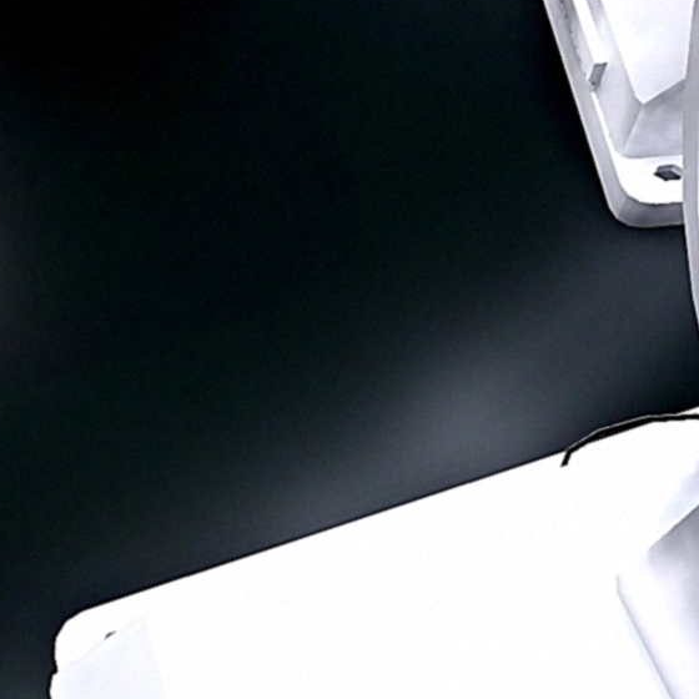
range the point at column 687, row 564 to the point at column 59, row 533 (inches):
4
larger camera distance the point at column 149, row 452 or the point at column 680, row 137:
point at column 680, row 137
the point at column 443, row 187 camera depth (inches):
8
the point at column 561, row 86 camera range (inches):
9
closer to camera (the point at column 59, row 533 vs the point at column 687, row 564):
point at column 687, row 564
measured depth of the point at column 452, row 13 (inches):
9
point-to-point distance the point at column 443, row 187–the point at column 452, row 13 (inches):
2
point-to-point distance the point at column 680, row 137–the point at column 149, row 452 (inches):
5
